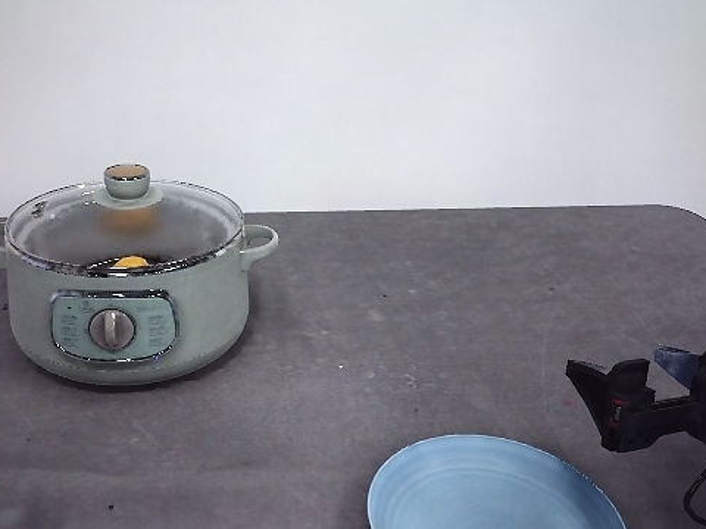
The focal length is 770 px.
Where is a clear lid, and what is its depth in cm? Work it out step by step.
Position in the image: (106, 216)
Endpoints: (4, 225), (242, 210)
Span in pixels = sqrt((242 - 4)^2 + (225 - 210)^2) = 238 px
Actual span ≈ 23.7 cm
Distance = focal length * actual span / span in pixels = 770 * 23.7 / 238 = 76.7 cm
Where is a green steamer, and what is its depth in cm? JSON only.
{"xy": [168, 319], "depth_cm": 71.5}
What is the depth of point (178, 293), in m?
0.718
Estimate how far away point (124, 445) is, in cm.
68.8
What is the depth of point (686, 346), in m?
0.888
